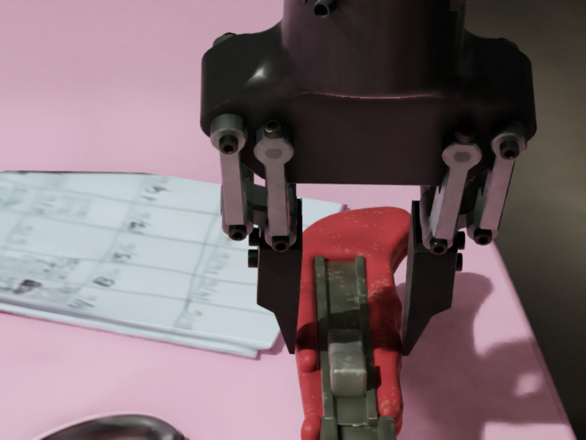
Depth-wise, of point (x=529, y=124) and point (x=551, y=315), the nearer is point (x=529, y=124).
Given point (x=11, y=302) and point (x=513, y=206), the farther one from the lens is point (x=513, y=206).
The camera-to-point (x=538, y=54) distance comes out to 2.64 m.
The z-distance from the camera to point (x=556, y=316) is 2.24 m.
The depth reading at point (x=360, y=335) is 0.85 m.
